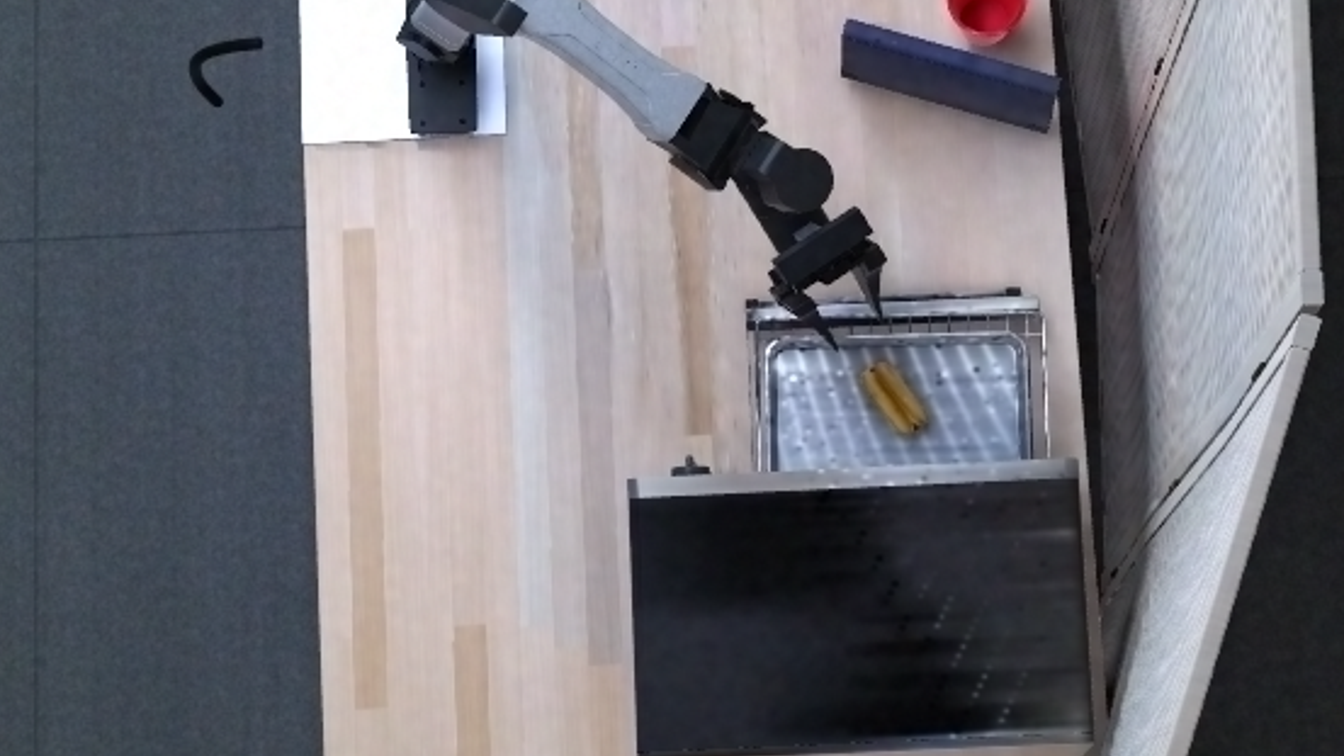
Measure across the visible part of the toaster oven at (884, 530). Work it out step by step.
True span ≈ 41.3 cm
Edges: (630, 542), (1080, 521)
Span in the image = √((1080 − 630)² + (542 − 521)²) = 450 px
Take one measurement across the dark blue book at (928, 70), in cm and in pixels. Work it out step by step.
True span ≈ 21.6 cm
Edges: (841, 46), (1054, 106)
Span in the image = √((1054 − 841)² + (106 − 46)²) = 221 px
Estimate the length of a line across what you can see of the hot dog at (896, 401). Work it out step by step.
True span ≈ 7.5 cm
Edges: (871, 367), (918, 429)
Span in the image = √((918 − 871)² + (429 − 367)²) = 78 px
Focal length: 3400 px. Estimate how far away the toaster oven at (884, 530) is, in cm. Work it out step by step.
Distance from the camera = focal length × true span / span in the image = 3400 × 41.3 / 450 = 312.0 cm
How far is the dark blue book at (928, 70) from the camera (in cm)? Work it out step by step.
Distance from the camera = focal length × true span / span in the image = 3400 × 21.6 / 221 = 332.3 cm
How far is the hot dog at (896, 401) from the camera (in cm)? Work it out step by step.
Distance from the camera = focal length × true span / span in the image = 3400 × 7.5 / 78 = 326.9 cm
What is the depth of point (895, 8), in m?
3.44
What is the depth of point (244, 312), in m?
4.20
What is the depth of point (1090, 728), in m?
3.07
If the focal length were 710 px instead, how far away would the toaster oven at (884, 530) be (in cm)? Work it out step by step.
Distance from the camera = focal length × true span / span in the image = 710 × 41.3 / 450 = 65.2 cm
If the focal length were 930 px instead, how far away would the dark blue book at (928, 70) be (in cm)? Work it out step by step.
Distance from the camera = focal length × true span / span in the image = 930 × 21.6 / 221 = 90.9 cm
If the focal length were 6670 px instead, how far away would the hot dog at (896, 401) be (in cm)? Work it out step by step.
Distance from the camera = focal length × true span / span in the image = 6670 × 7.5 / 78 = 641.3 cm
